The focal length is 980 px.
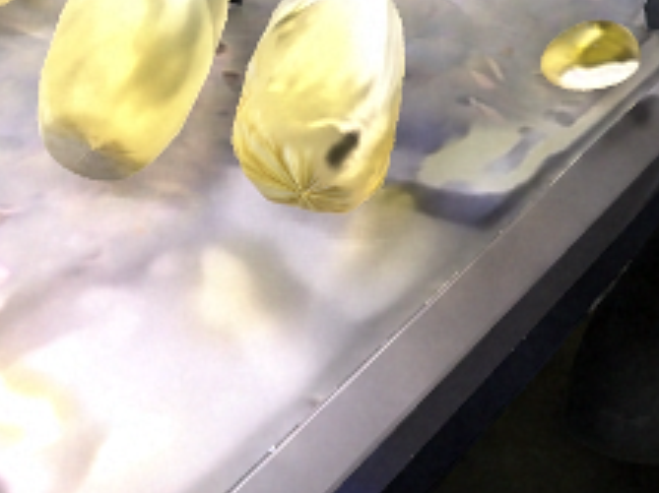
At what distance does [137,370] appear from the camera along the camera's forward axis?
0.278m

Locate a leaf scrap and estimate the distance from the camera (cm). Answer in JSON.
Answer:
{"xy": [565, 63], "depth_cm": 37.7}

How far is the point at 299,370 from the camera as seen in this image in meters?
0.286

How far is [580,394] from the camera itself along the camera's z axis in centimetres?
110.2

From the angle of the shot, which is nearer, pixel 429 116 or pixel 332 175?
pixel 332 175

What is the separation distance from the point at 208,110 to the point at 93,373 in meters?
0.111

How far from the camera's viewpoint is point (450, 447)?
36.39 inches

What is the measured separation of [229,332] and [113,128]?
0.069 m

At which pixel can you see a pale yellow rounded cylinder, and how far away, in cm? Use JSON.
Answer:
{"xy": [131, 1], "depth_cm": 30.5}

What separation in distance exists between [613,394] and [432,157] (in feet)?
2.593

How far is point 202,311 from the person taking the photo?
294 mm

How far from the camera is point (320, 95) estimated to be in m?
0.290

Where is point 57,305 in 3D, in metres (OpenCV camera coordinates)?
(-0.080, 0.017, 0.287)

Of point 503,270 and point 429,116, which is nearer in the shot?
point 503,270

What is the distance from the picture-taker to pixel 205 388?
27.8 cm

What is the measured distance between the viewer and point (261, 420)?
0.275 metres

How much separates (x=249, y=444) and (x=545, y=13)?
235 mm

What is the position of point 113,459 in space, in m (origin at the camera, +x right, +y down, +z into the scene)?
(-0.058, 0.057, 0.261)
